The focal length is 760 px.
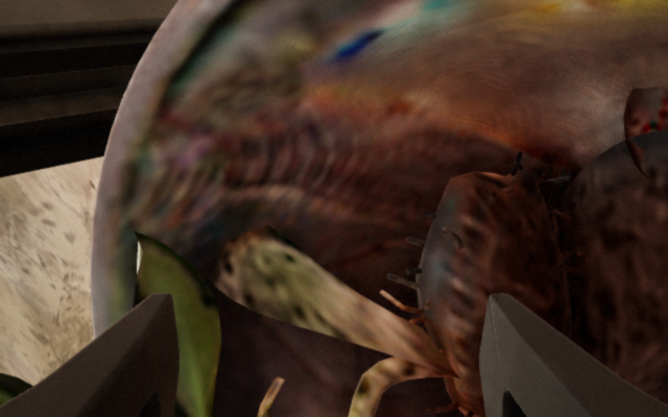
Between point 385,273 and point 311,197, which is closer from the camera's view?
point 311,197

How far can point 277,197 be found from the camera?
172 mm

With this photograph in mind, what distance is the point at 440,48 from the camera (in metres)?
0.158

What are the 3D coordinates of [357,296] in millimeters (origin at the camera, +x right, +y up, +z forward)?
(5, -21, 178)

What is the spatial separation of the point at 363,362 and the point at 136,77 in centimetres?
10.4

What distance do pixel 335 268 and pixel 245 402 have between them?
4.0cm

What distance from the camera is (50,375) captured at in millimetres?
83

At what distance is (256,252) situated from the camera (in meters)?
0.173

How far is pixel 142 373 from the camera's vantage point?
0.095 m

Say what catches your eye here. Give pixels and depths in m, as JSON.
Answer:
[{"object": "small plant", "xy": [271, 276], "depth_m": 0.175}]

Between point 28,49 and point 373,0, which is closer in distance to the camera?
point 373,0

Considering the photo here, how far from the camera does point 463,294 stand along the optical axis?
16.6 centimetres

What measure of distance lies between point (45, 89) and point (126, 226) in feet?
1.239

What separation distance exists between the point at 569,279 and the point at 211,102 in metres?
0.104

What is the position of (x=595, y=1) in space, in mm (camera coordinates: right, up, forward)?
(49, 39, 143)

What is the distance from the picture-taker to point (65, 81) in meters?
0.497

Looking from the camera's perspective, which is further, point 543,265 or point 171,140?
point 543,265

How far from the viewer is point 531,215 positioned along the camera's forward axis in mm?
171
